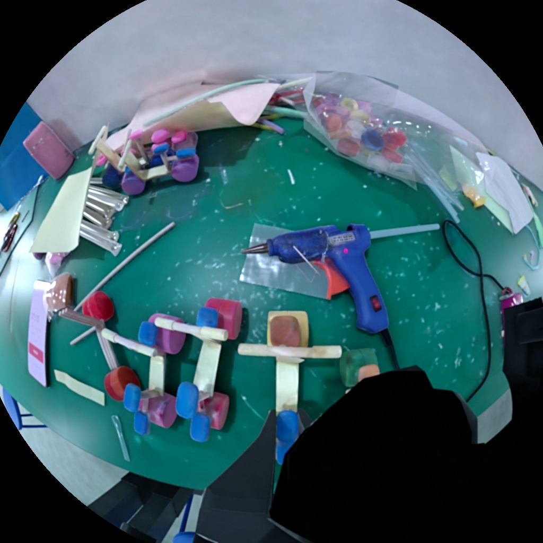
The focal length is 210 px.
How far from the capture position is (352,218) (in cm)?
21.3

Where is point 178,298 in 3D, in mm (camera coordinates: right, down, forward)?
(-91, 26, 188)

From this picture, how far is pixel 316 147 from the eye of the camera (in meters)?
0.25

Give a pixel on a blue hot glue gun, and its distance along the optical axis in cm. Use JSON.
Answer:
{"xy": [326, 245], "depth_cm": 17.6}

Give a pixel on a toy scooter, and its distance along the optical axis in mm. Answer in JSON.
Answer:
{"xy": [283, 342], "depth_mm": 121}

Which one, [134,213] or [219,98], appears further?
[219,98]

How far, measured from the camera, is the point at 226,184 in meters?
0.23

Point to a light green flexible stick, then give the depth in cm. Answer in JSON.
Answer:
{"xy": [169, 111], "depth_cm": 23.9}

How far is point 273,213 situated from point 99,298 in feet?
0.69

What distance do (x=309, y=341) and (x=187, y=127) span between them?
0.28 meters

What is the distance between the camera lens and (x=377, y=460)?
0.041 feet

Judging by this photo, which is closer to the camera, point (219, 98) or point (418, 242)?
point (418, 242)

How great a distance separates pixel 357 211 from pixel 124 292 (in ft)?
0.92

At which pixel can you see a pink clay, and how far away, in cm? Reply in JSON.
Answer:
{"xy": [53, 263], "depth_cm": 18.1}

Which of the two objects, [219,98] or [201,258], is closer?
[201,258]

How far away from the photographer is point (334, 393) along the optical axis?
0.16 m

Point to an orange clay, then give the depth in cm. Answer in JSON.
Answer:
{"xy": [59, 290], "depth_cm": 16.2}

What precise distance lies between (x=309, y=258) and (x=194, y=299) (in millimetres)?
115

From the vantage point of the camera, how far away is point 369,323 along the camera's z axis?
0.16 m

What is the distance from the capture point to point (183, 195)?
0.734 feet

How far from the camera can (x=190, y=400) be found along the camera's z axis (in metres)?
0.10

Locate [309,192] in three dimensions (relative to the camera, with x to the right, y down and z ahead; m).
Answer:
(0.044, -0.091, 0.223)
